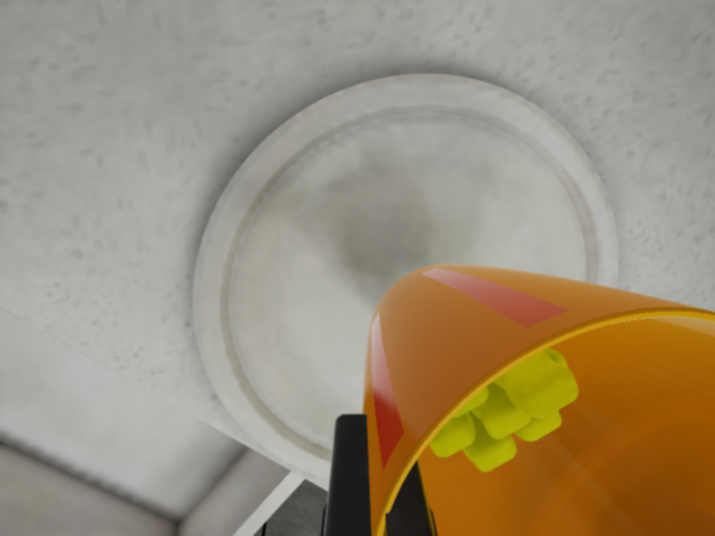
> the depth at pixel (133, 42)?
about 12.9 centimetres
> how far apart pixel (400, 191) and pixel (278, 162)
about 5.2 centimetres
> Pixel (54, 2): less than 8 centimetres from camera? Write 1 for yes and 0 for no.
0
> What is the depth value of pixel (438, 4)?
about 13.9 centimetres
